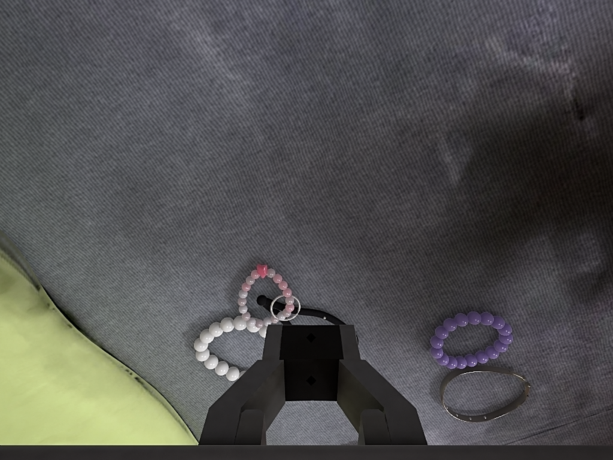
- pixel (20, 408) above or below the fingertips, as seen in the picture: Below
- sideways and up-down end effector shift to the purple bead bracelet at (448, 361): 11 centimetres to the right, then 12 centimetres down
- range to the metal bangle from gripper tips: 23 centimetres
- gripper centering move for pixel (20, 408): 22 centimetres to the left, then 15 centimetres down
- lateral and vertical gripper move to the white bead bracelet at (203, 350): 8 centimetres to the left, then 12 centimetres down
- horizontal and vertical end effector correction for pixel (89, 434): 18 centimetres to the left, then 19 centimetres down
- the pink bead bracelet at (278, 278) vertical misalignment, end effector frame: 5 centimetres down
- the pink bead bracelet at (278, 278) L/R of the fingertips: Left
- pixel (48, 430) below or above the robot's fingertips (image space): Below
